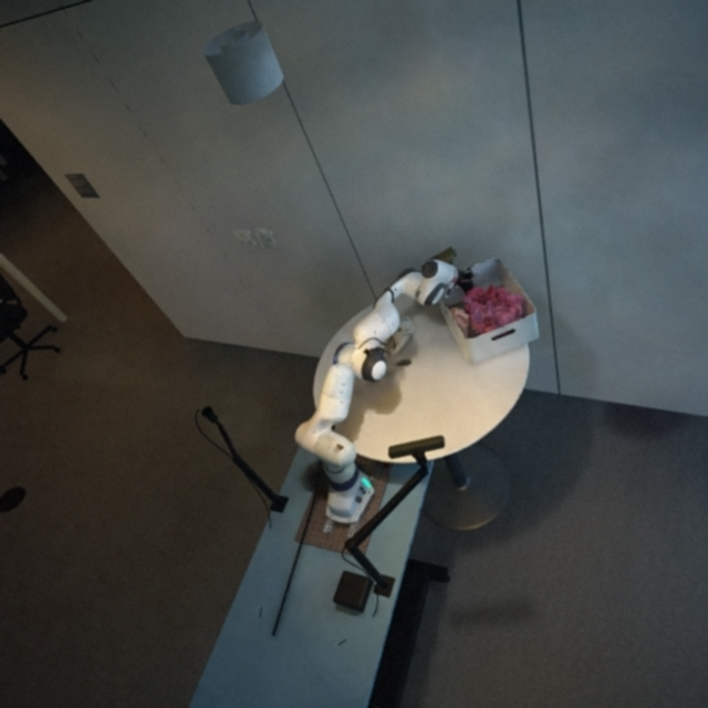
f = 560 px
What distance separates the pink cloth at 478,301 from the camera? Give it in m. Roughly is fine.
2.3 metres
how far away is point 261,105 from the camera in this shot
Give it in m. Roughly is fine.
2.5 metres
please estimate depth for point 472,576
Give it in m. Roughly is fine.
2.8 metres
